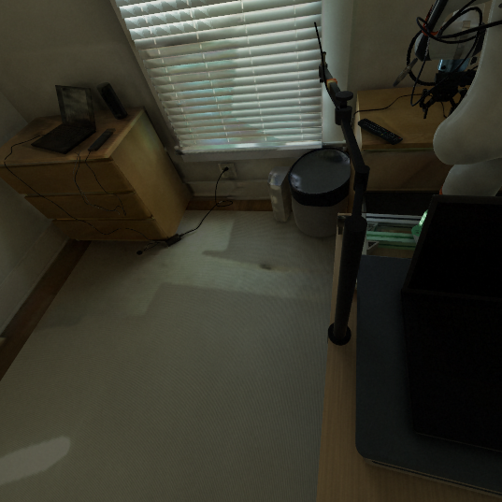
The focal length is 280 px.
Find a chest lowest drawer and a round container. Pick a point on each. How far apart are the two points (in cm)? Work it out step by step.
Chest lowest drawer: pixel (141, 225), depth ≈ 185.2 cm
Round container: pixel (321, 221), depth ≈ 166.8 cm
Difference in the image plane ≈ 115.3 cm
Depth difference = 185.2 − 166.8 = 18.4 cm
Straight-line distance = √(difference in the image plane² + depth difference²) = √(115.3² + 18.4²) = 116.8 cm
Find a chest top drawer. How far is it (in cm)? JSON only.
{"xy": [60, 173], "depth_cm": 155.4}
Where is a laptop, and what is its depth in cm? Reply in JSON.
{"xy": [500, 354], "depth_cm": 48.2}
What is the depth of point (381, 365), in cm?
51.8
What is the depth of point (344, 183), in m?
1.47
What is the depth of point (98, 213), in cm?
180.7
